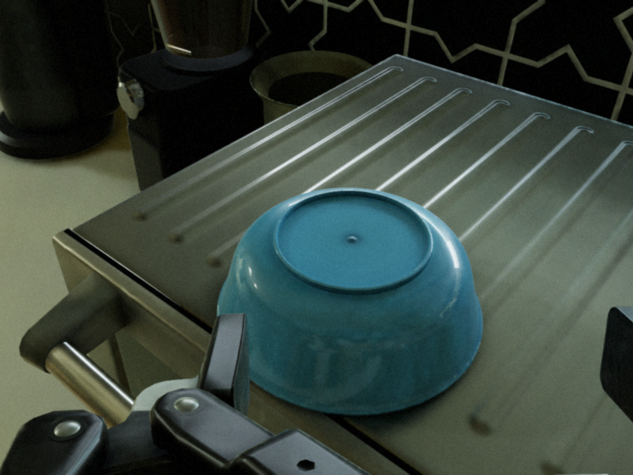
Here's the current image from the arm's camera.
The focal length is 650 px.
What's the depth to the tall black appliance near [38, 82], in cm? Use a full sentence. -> The tall black appliance near [38, 82] has a depth from the camera of 81.2 cm.
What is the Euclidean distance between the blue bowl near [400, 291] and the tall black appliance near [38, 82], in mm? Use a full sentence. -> The tall black appliance near [38, 82] lies at a distance from the blue bowl near [400, 291] of about 721 mm.
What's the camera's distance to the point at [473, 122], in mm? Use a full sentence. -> The camera is separated from the point at [473, 122] by 421 mm.
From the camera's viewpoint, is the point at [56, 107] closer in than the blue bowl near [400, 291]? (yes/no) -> no
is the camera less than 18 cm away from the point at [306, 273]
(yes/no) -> no
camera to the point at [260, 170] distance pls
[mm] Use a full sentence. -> Measured from the camera, the point at [260, 170] is 377 mm away.
